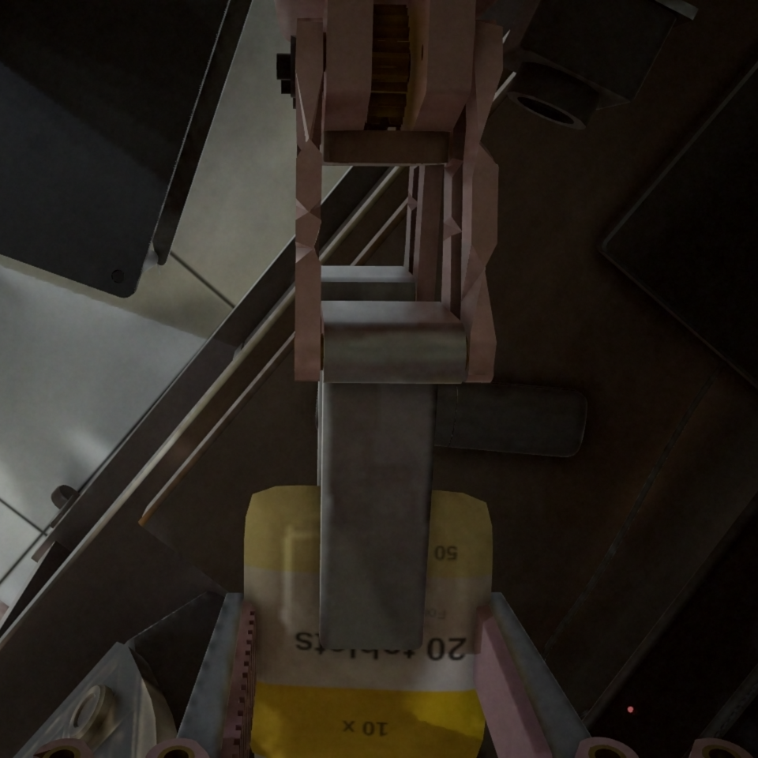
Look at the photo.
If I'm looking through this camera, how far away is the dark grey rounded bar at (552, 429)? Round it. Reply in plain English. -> Estimated at 43 cm.
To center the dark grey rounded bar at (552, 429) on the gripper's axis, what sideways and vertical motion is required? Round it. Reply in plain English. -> It's 11 cm right and 2 cm down in the gripper's frame.
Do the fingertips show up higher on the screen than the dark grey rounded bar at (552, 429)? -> No.
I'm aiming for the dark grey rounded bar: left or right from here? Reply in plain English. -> Looks like right.
